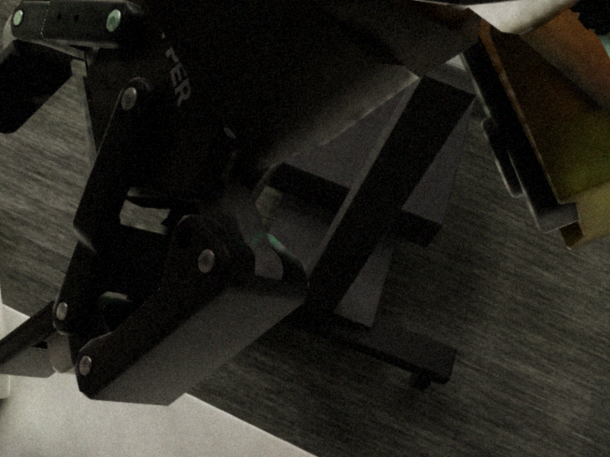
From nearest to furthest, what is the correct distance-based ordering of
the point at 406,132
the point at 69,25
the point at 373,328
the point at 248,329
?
the point at 248,329, the point at 69,25, the point at 406,132, the point at 373,328

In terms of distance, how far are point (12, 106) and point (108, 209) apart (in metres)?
0.097

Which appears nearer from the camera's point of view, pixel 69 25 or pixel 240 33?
pixel 240 33

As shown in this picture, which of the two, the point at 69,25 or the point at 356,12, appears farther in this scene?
the point at 69,25

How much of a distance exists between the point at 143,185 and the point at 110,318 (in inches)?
1.39

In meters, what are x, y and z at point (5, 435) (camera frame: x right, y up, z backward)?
(-0.094, -0.065, -0.300)

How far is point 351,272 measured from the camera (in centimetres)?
161.4

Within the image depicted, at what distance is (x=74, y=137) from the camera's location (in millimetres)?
2007

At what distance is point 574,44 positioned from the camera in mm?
246

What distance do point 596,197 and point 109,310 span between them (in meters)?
0.125

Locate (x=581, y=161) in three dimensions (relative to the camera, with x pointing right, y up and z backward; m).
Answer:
(0.066, 0.016, -0.240)

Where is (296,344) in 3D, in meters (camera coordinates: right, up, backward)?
(-0.016, -0.226, -1.898)

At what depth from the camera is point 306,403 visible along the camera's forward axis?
1.840 meters

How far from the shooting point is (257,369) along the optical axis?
1.848 meters

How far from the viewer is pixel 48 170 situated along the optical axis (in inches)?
76.78

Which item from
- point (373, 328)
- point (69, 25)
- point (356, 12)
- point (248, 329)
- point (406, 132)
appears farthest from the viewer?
point (373, 328)

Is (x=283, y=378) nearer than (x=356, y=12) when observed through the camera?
No

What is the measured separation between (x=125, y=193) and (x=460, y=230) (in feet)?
6.379

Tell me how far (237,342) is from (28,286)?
5.428 feet

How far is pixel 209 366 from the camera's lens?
9.47 inches

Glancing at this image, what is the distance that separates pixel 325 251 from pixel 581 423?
0.739 m

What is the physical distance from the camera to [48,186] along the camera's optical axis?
1.930 m

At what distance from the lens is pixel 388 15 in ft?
0.652
